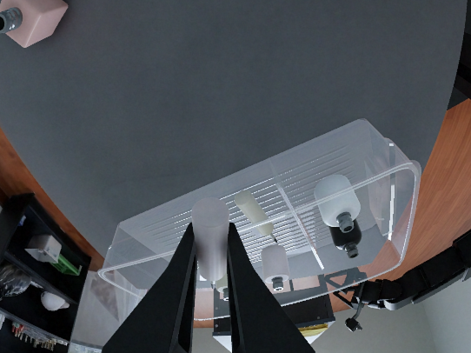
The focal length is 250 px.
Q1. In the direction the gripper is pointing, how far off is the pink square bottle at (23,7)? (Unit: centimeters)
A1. 4.6 centimeters

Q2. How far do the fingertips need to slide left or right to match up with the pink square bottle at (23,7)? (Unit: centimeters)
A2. Left by 9.8 centimeters

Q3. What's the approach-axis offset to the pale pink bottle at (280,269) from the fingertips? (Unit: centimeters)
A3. 4.2 centimeters

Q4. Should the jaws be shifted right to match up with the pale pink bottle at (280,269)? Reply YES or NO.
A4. YES

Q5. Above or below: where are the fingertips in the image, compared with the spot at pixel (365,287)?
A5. Above

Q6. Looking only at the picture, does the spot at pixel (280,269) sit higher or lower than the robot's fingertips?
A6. Lower

